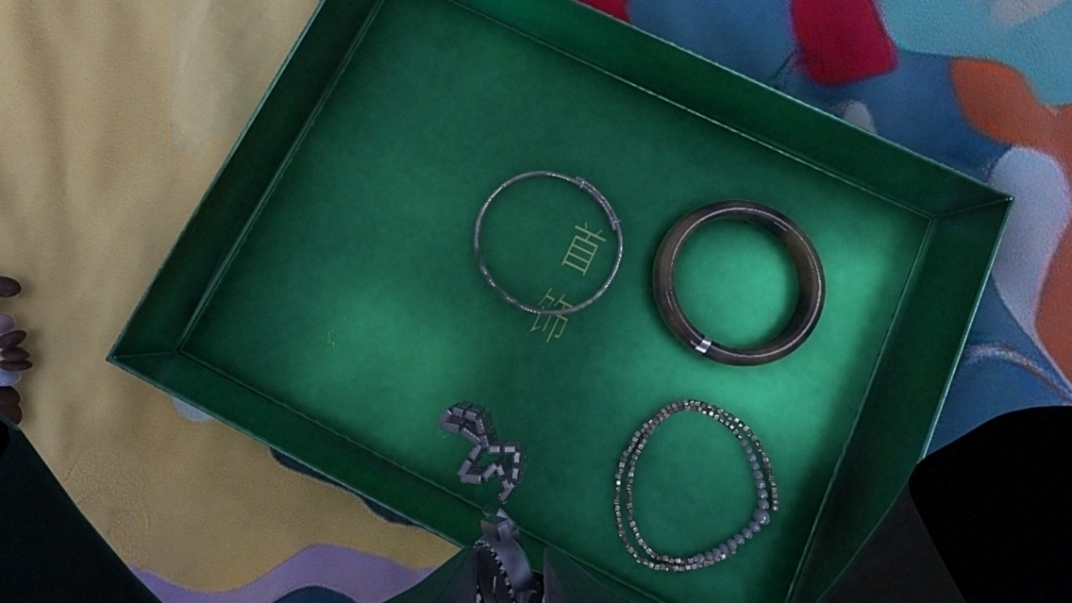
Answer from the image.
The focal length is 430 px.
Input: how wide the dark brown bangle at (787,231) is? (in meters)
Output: Best guess: 0.075 meters.
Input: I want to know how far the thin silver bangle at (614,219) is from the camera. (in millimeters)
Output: Estimated at 200 millimeters.
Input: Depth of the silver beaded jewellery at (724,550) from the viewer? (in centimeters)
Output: It's roughly 18.2 centimeters from the lens.
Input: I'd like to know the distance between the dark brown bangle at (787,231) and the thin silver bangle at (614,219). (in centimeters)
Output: Around 7.6 centimeters, point to point.
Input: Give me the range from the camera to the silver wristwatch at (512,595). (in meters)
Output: The camera is 0.088 meters from the silver wristwatch at (512,595).
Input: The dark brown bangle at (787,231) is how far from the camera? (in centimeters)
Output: I'd say 19.2 centimeters.
